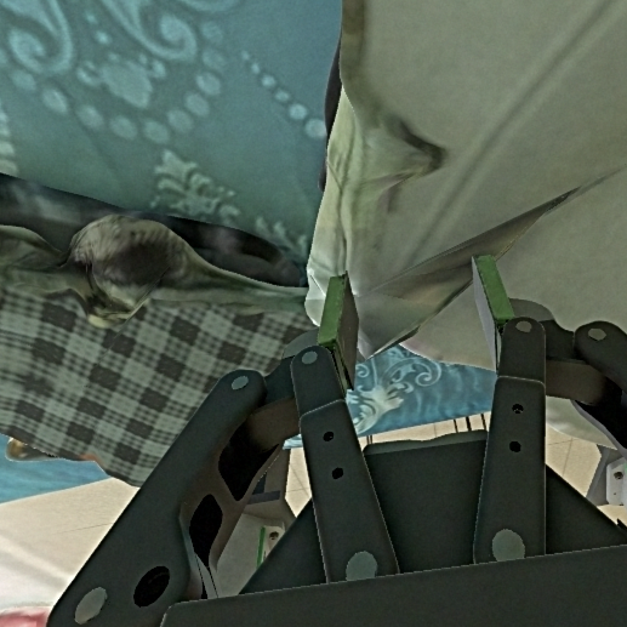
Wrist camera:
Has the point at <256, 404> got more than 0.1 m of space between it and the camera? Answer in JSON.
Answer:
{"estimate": true}
